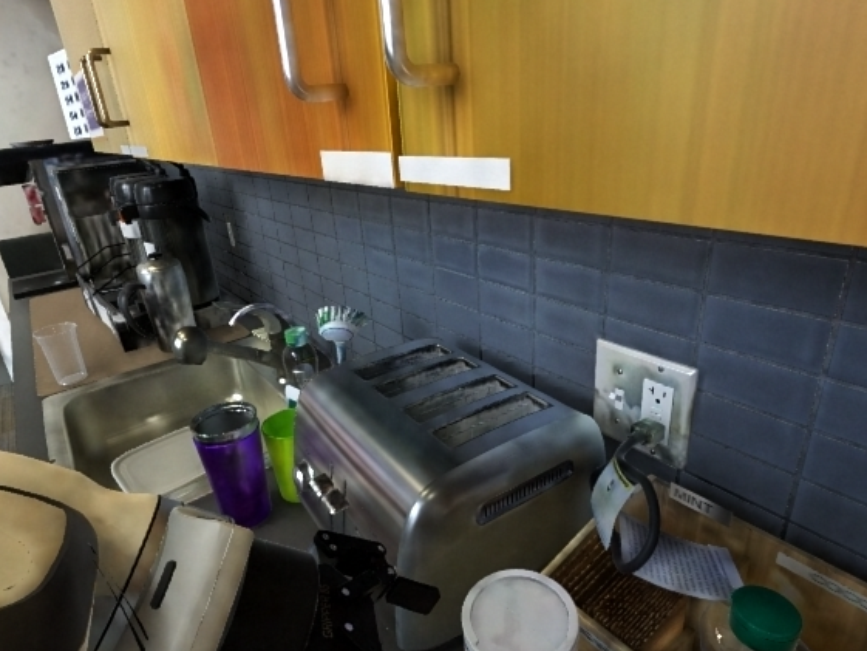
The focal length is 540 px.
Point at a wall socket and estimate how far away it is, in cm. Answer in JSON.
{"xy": [618, 367], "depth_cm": 57.1}
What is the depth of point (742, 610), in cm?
35.8
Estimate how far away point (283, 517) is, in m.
0.753
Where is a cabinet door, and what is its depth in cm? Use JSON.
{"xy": [147, 31], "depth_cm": 59.2}
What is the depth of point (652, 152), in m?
0.170
